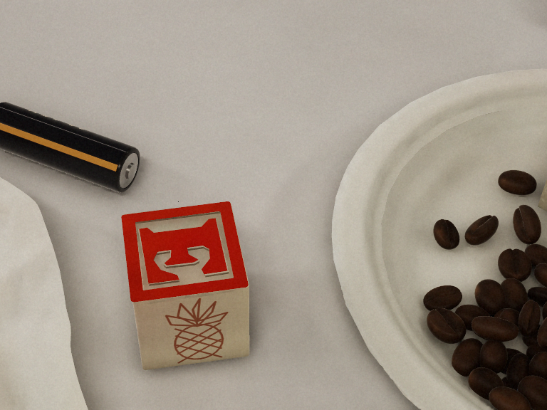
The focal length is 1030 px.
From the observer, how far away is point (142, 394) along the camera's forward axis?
0.270 meters

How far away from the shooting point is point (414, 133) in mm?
315

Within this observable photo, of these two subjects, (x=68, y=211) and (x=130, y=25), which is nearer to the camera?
(x=68, y=211)

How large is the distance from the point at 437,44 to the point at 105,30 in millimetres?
118

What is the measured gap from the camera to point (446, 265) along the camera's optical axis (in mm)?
298

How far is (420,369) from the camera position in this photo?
10.11 inches

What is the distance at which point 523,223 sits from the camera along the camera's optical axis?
0.302m

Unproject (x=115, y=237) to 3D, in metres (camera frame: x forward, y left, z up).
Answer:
(0.305, 0.047, -0.010)

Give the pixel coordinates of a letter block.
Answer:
(194,295)

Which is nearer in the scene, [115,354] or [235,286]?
[235,286]

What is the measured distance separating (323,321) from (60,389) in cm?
7.7

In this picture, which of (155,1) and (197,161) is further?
(155,1)

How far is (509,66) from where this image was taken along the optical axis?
0.361 m

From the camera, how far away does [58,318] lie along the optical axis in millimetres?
257

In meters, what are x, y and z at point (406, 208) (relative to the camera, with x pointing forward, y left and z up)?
(0.307, -0.039, -0.001)

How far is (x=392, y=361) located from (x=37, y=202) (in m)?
0.122

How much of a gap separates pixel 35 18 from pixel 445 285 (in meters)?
0.182

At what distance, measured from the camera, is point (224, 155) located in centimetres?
32.9

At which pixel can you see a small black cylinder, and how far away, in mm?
(111, 166), 306 mm

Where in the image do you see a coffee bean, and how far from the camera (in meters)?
(530,319), 0.276 meters
